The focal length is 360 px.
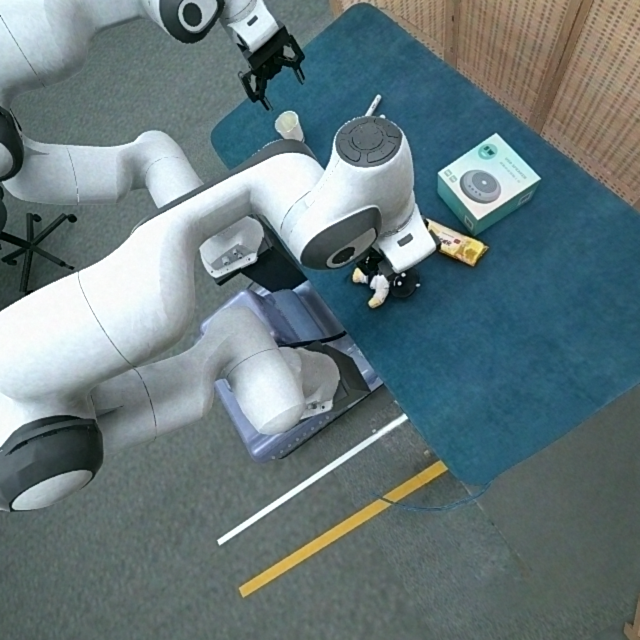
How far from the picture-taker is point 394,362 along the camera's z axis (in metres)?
0.928

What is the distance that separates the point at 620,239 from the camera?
829mm

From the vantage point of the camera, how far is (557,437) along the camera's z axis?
0.785 m

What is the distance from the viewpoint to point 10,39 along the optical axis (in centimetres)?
50.4

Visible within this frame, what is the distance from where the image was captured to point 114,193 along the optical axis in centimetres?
73.0

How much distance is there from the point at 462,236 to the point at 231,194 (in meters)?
0.678

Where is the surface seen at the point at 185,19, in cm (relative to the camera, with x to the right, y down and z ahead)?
(-22.3, -49.7, 59.6)

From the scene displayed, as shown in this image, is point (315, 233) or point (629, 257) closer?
point (315, 233)

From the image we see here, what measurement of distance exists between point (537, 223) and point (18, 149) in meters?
1.063

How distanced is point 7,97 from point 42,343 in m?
0.497

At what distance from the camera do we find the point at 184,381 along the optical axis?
20.85 inches

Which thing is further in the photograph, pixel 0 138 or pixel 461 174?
pixel 461 174

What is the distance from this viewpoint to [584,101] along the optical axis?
1.167 m

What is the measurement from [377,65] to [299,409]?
1118 mm

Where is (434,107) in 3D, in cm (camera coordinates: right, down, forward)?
(33.3, -61.8, 104.7)

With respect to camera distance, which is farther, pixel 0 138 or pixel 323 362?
pixel 323 362

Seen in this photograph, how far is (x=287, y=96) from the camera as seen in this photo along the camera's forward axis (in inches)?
48.35
